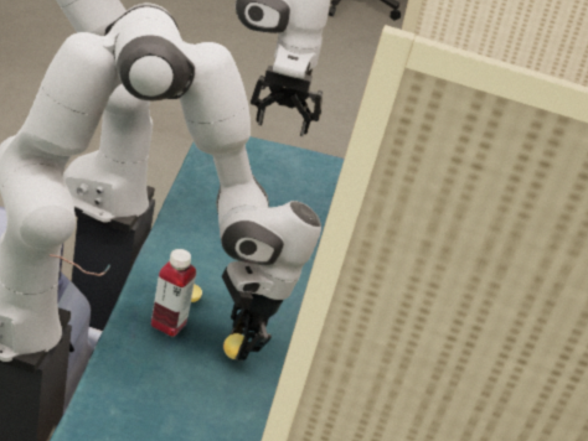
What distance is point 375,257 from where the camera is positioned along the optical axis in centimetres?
114.2

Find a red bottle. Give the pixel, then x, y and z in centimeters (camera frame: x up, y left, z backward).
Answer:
(174, 314), at (-18.5, 23.7, -199.1)

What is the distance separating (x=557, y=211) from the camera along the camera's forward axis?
105.7 cm

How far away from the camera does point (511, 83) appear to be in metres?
0.989

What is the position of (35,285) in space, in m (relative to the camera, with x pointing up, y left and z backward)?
(-0.117, 0.467, -1.806)

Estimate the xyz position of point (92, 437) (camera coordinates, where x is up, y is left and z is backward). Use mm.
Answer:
(-387, 358, -1772)

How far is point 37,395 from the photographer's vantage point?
6.307ft

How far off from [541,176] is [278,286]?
2.951ft

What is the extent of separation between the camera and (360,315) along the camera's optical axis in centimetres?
119.0

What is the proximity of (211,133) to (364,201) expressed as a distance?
0.626 meters

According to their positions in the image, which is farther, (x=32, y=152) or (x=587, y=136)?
(x=32, y=152)

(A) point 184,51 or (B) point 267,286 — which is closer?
(A) point 184,51

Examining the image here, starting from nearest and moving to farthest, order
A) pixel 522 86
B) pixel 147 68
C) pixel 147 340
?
1. pixel 522 86
2. pixel 147 68
3. pixel 147 340

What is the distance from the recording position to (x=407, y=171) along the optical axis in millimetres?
1077

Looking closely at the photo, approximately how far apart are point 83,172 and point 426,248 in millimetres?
1310

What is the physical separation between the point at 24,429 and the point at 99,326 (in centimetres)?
52.0

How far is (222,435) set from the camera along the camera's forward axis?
6.047 feet

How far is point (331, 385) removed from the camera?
49.52 inches
